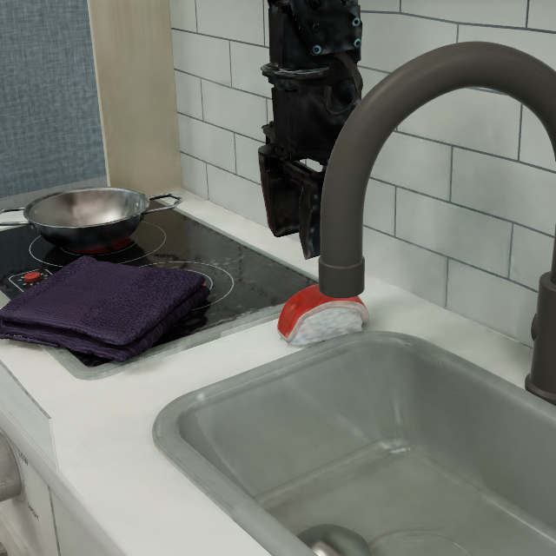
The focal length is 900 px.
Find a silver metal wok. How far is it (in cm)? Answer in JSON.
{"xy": [88, 208], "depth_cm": 75.2}
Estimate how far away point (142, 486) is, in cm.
42.9
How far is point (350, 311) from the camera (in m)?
0.558
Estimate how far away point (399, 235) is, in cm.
61.7
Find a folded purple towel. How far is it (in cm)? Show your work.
Location: (134, 311)
Edges: (15, 296), (178, 319)
Size in pixels = √((178 - 15)² + (319 - 296)²) = 165 px
Physical size ≈ 10.6 cm
Depth = focal length × physical size / size in pixels = 900 × 10.6 / 165 = 57.8 cm
